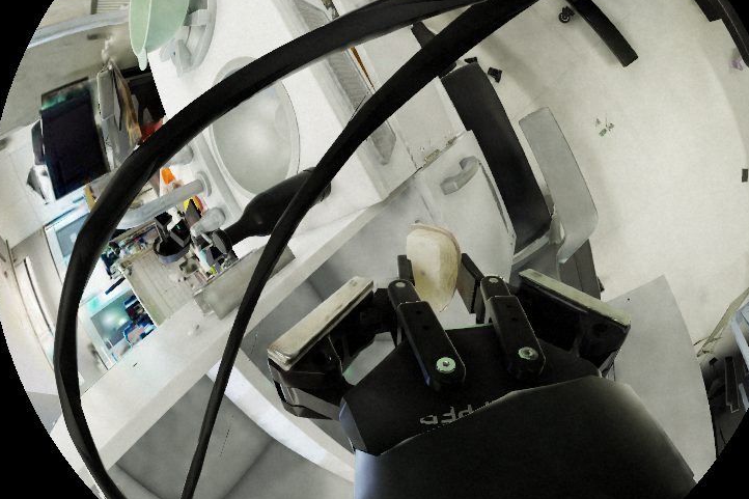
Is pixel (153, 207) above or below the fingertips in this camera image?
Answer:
Above.
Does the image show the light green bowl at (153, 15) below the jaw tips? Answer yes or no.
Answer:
No.
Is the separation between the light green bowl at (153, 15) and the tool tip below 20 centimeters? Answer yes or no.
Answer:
No.
